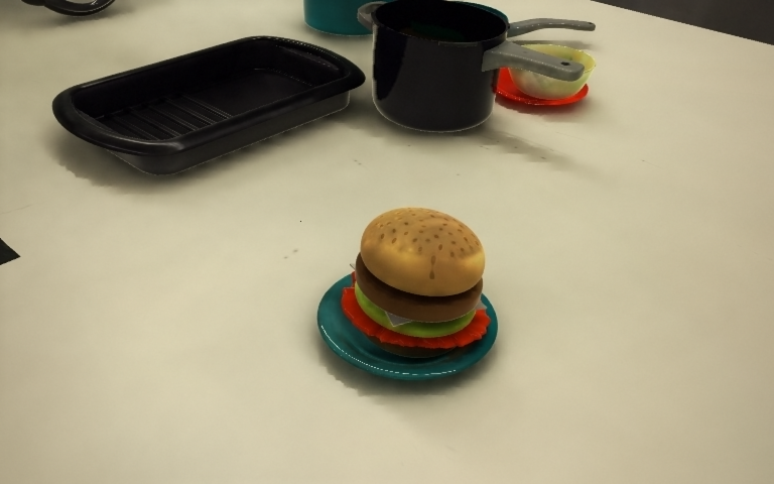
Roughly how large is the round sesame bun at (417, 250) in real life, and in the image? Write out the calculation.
Physical size ≈ 6.4 cm
Edges: (361, 236), (484, 267)
Size in the image = √((484 - 361)² + (267 - 236)²) = 127 px
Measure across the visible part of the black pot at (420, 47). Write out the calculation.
Physical size ≈ 17.2 cm
Edges: (372, 66), (584, 66)
Size in the image = 584 - 372 = 212 px
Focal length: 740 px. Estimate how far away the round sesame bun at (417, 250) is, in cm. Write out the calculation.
Depth = focal length · physical size / size in the image = 740 · 6.4 / 127 = 37.3 cm
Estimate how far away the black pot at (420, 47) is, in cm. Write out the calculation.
Depth = focal length · physical size / size in the image = 740 · 17.2 / 212 = 60.0 cm
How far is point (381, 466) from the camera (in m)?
0.338
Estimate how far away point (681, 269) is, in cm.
47.8
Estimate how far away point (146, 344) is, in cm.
39.9
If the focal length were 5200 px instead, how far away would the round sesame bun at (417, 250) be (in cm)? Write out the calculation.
Depth = focal length · physical size / size in the image = 5200 · 6.4 / 127 = 262.0 cm
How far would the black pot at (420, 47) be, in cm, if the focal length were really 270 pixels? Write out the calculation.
Depth = focal length · physical size / size in the image = 270 · 17.2 / 212 = 21.9 cm
